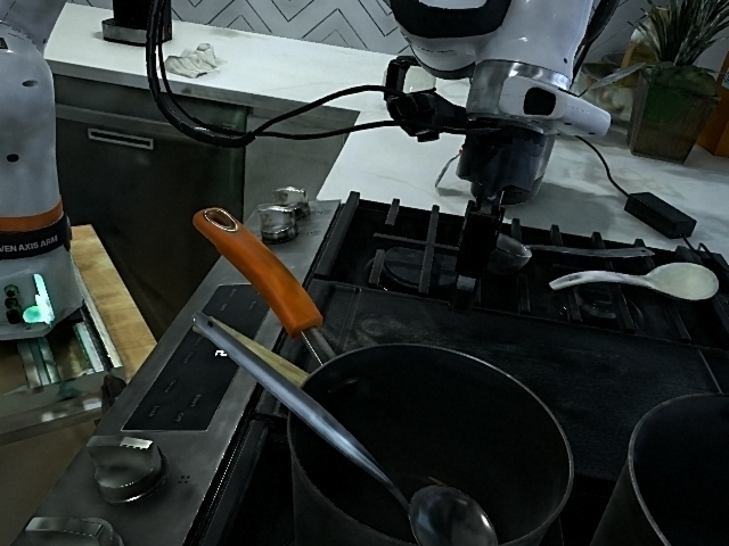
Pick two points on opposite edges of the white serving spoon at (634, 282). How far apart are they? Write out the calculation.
Physical span ≈ 20.5 cm
Edge pixels: (550, 282), (718, 282)
Span in the image = 718 − 550 = 168 px
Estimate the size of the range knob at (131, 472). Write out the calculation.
Physical span ≈ 5.0 cm
Edge pixels: (122, 435), (139, 500)
Span in the image = √((139 − 122)² + (500 − 435)²) = 67 px
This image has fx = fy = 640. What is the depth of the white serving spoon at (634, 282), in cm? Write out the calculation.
Depth = focal length × physical span / span in the image = 640 × 20.5 / 168 = 78.1 cm
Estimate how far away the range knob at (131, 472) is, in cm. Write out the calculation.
Depth = focal length × physical span / span in the image = 640 × 5.0 / 67 = 47.8 cm
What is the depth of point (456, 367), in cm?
45.6
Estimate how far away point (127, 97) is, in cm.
151.8
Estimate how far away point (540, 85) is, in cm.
53.4
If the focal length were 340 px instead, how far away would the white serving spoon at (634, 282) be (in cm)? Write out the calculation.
Depth = focal length × physical span / span in the image = 340 × 20.5 / 168 = 41.5 cm
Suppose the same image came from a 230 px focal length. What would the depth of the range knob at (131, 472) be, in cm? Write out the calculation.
Depth = focal length × physical span / span in the image = 230 × 5.0 / 67 = 17.2 cm
